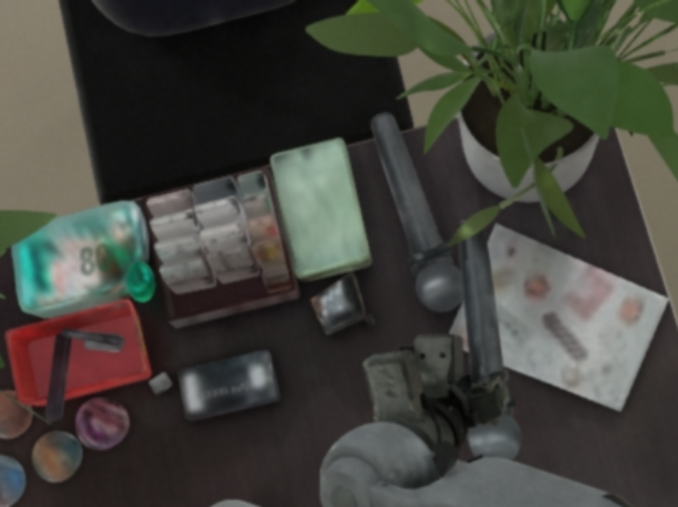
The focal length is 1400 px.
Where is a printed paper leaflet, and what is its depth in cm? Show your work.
Position in the image: (590, 334)
Edges: (532, 377), (582, 261)
Size in pixels = √((582 - 532)² + (377 - 261)²) = 126 px
True size ≈ 14.2 cm
Distance from the camera = focal length × true size / size in pixels = 1400 × 14.2 / 126 = 157.8 cm
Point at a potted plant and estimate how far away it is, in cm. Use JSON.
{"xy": [530, 87], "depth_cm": 144.5}
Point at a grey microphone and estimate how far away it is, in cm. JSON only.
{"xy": [485, 321], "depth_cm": 144.0}
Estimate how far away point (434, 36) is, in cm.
120.3
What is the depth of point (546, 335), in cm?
154.5
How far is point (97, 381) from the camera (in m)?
1.584
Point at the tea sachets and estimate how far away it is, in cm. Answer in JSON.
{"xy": [240, 257], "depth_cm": 152.2}
